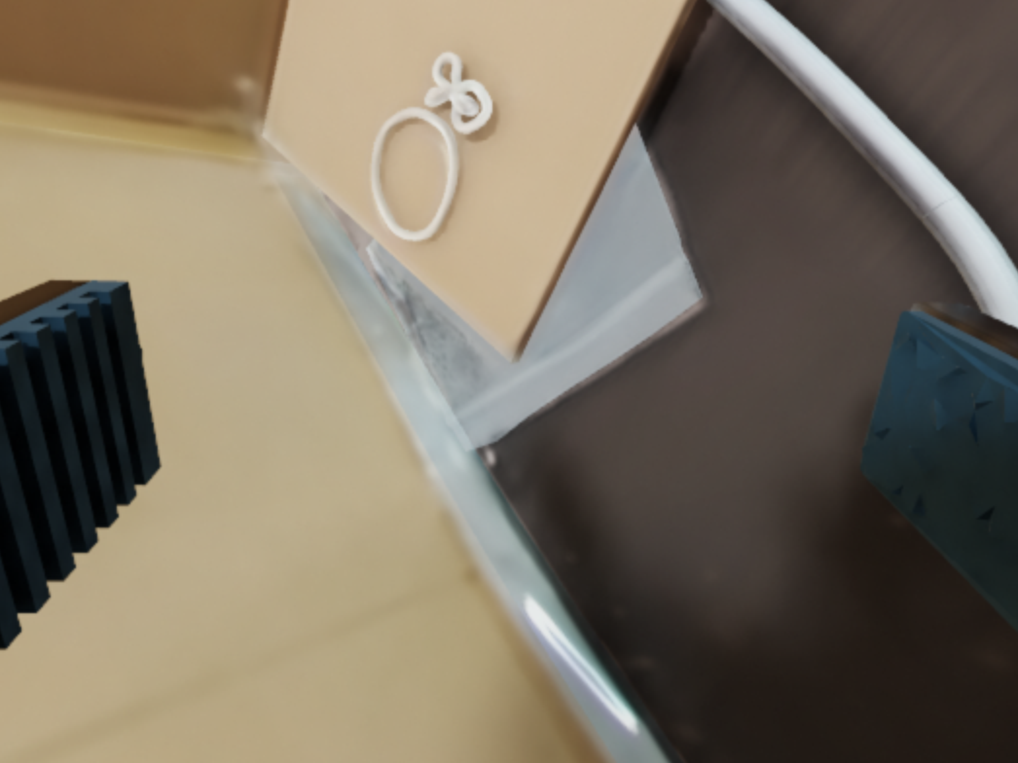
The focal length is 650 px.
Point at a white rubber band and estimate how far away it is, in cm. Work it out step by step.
Pixel: (386, 213)
Endpoints: (415, 107), (415, 241)
Span in pixels = 241 - 107 = 134 px
True span ≈ 4.4 cm
Depth = focal length * true span / span in pixels = 650 * 4.4 / 134 = 21.3 cm
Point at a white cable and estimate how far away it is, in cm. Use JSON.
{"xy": [1013, 304], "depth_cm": 11.2}
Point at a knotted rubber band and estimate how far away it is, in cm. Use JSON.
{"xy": [433, 94], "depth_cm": 20.6}
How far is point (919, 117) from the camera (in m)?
0.126
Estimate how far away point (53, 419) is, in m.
0.060
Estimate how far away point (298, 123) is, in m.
0.278
